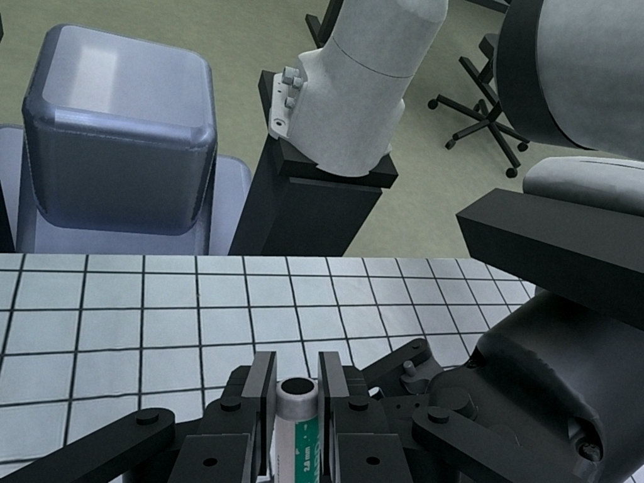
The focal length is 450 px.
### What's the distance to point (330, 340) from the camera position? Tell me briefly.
About 17.5 in.

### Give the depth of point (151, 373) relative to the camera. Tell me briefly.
About 14.3 in from the camera.

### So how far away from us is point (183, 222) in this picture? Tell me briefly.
About 24.6 in.

